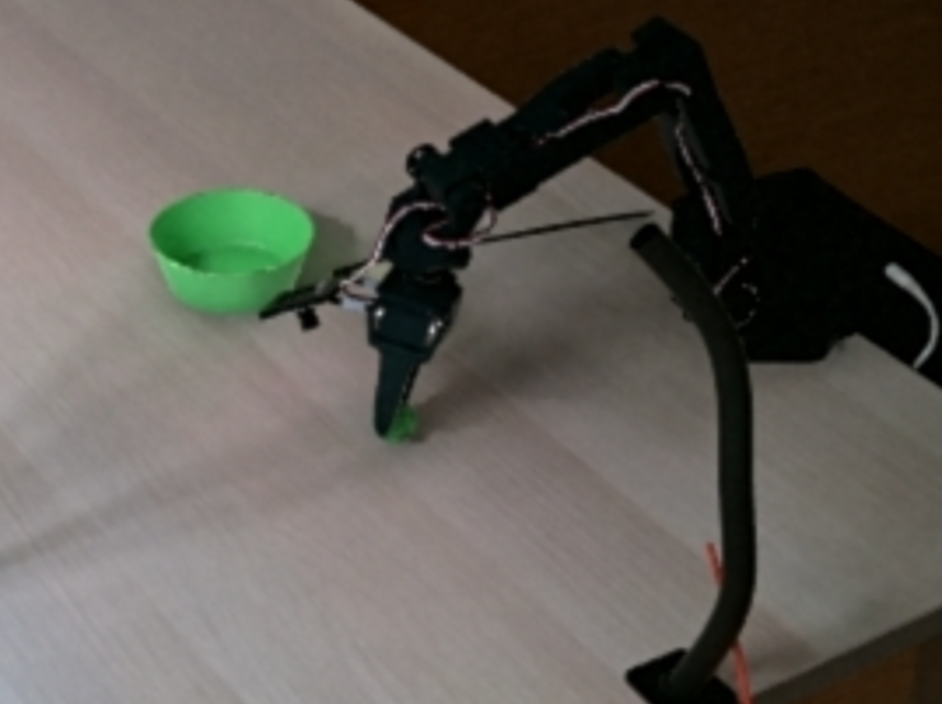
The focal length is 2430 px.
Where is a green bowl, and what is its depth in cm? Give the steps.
Location: (194, 253)
Edges: (154, 252), (304, 252)
Size in the image = 304 - 154 = 150 px
True size ~ 10.6 cm
Depth = focal length * true size / size in the image = 2430 * 10.6 / 150 = 171.7 cm
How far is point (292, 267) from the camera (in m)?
1.652
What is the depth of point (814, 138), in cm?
333.6
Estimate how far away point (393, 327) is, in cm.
147.6
